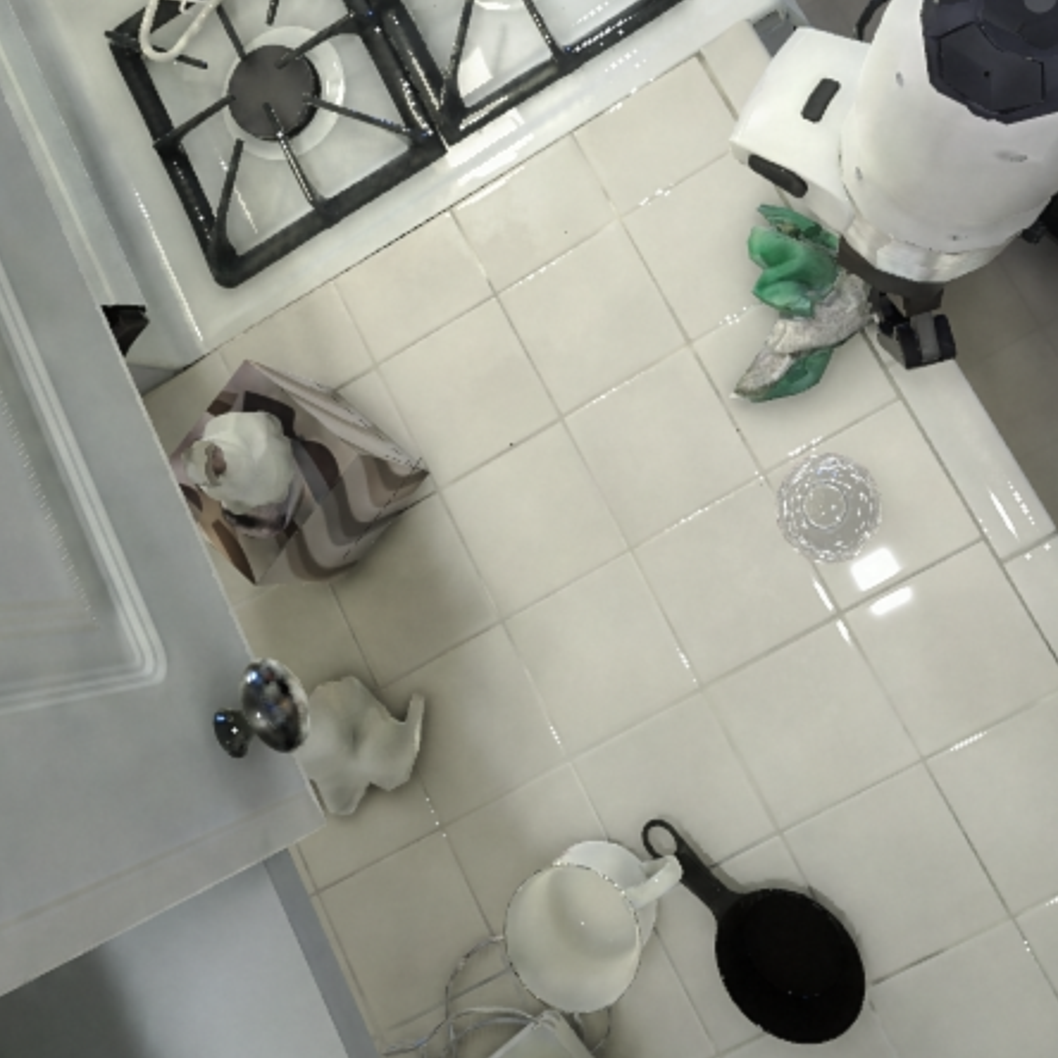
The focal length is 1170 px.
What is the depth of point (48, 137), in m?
0.863
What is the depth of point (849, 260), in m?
0.564
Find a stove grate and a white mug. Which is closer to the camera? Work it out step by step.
Stove grate: at (420, 129), depth ≈ 93.5 cm
White mug: at (587, 951), depth ≈ 81.3 cm
Compare the depths: 81.3 < 93.5
Closer to the camera: white mug
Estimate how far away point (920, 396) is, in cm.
82.4
